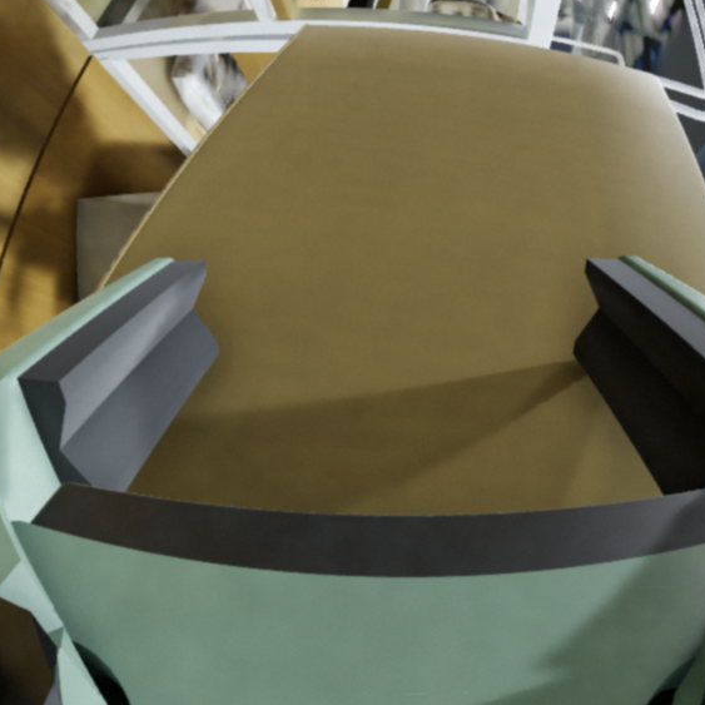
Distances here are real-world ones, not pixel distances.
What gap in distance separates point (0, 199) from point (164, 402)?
635 millimetres

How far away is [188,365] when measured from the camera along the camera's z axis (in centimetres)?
8.8

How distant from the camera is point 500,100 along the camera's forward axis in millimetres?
145

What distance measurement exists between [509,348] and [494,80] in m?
0.116

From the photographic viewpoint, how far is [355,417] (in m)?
0.093

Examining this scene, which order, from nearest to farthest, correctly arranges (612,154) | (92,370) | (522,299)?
(92,370) < (522,299) < (612,154)

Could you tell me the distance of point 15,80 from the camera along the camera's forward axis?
439 mm

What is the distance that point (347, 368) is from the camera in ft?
0.324

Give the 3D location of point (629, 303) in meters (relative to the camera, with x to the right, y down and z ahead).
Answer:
(0.045, -0.007, 0.067)

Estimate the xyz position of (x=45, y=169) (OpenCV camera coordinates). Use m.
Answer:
(-0.447, -0.253, 0.549)

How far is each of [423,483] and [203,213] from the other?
0.094 metres

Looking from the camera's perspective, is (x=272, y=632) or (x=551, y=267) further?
(x=551, y=267)

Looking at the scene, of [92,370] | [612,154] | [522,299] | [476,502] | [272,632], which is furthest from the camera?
[612,154]

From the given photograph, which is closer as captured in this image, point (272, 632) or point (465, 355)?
point (272, 632)

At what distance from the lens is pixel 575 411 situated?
9.0 centimetres

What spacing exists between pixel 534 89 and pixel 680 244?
0.272 ft

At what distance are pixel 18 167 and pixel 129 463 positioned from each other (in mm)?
662

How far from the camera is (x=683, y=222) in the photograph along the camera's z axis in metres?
0.112

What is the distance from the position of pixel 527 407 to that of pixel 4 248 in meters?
0.692

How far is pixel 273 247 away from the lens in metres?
0.117

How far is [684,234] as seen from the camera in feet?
0.360

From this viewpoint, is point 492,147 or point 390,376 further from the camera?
point 492,147

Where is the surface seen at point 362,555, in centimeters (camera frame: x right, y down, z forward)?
(0.1, 1.2, 2.7)
